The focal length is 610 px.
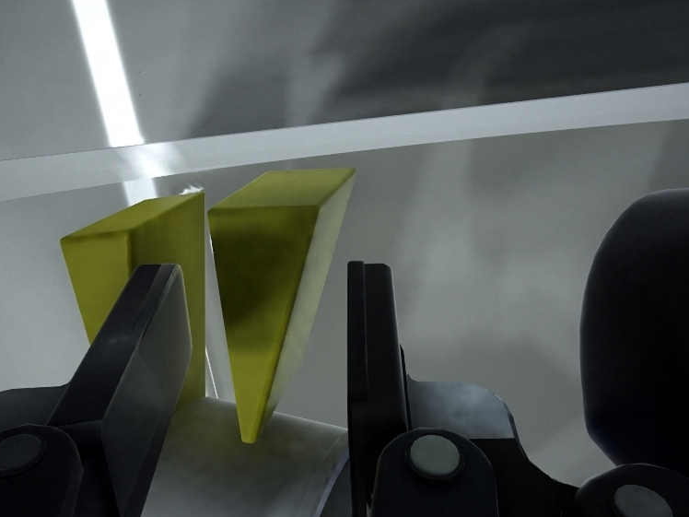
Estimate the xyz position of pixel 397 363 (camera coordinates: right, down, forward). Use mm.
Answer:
(7, 13, 77)

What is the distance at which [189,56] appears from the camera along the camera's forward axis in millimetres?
128

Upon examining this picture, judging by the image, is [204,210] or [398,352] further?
[204,210]

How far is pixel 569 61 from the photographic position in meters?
0.111

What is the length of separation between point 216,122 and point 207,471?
0.073 m

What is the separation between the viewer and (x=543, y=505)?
0.061m

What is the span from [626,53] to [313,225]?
6.5 centimetres

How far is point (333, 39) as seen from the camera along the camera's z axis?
0.393 feet

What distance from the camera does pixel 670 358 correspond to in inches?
3.03

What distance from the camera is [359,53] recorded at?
0.120 m

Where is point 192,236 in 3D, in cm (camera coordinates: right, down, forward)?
(-3.2, -0.5, 12.9)

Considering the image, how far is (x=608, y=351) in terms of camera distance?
0.289ft

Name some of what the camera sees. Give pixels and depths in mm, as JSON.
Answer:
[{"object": "toy cheese wedge", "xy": [290, 221], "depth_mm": 97}]

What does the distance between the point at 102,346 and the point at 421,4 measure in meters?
0.083

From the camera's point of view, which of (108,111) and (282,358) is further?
(108,111)

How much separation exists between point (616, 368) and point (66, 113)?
0.413 feet

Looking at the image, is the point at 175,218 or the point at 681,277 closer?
the point at 681,277

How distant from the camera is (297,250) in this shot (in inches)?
3.90
